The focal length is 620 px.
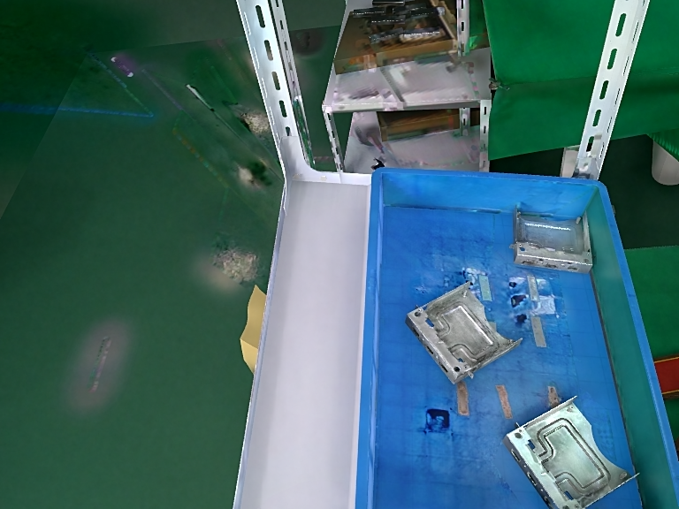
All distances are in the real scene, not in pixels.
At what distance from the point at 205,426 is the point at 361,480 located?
1.615 metres

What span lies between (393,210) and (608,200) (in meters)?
0.329

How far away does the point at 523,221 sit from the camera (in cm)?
100.9

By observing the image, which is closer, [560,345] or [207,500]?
[560,345]

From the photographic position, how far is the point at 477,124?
7.468 feet

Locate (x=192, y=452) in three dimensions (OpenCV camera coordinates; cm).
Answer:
(-50.4, 68.0, 213.2)

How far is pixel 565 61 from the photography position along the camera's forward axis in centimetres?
175.5

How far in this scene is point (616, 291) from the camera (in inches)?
34.53

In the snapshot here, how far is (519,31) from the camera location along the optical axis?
1.876 meters

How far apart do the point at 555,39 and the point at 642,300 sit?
0.950 metres

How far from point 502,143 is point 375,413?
4.147 ft

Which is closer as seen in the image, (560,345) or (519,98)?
(560,345)

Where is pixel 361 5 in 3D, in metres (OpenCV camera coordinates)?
(0.079, -0.909, 2.271)

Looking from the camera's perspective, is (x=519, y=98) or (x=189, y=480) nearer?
(x=519, y=98)

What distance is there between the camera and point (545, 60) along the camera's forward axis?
177.2 cm

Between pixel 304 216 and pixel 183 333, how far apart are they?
1.578 metres

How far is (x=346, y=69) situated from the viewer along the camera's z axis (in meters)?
2.034

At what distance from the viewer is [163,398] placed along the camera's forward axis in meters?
2.282

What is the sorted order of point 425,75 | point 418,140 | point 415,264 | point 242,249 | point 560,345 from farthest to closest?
1. point 242,249
2. point 418,140
3. point 425,75
4. point 415,264
5. point 560,345

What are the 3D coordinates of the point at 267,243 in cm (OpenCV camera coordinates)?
(-30.8, -4.7, 266.3)

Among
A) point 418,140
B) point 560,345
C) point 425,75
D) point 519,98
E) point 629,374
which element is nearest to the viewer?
point 629,374

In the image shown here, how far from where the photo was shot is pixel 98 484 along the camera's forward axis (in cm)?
211.7

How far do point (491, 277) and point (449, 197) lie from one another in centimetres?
15.2
